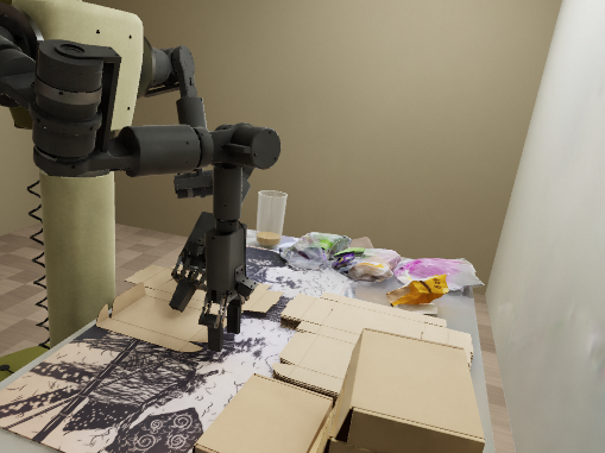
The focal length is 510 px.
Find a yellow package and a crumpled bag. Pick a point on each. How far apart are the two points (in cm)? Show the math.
Yellow package: at (435, 285), depth ≈ 111.7 cm
Crumpled bag: at (320, 246), depth ≈ 131.6 cm
Offset across the image ≈ 23.8 cm
Depth offset = 131.6 − 111.7 = 19.9 cm
Straight-line distance = √(offset across the image² + depth offset²) = √(23.8² + 19.9²) = 31.0 cm
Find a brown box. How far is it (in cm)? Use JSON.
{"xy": [422, 385], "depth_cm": 54.5}
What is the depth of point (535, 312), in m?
1.91
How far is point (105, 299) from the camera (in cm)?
116.9
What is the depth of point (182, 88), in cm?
133.7
